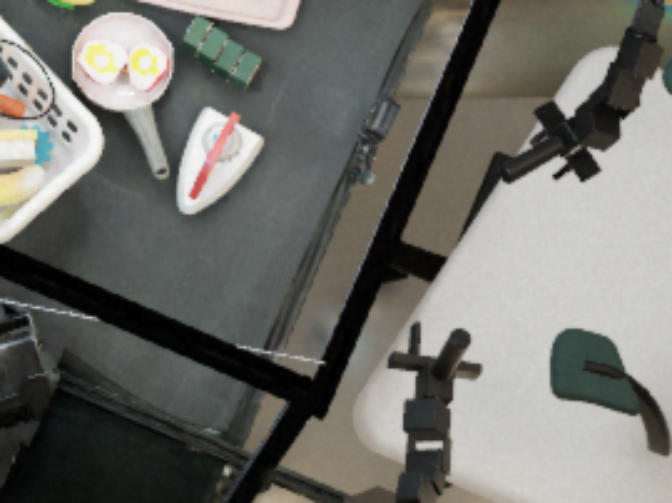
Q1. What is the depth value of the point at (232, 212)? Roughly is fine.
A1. about 3.9 metres

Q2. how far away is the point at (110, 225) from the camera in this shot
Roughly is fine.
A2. about 3.9 metres

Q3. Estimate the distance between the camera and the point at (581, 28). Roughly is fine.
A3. about 4.5 metres

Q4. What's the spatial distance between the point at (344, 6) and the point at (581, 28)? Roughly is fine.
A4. about 0.5 metres

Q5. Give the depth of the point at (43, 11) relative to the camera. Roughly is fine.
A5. about 4.0 metres

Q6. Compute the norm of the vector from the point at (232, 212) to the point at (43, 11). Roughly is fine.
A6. about 0.3 metres

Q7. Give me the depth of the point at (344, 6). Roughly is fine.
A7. about 4.0 metres

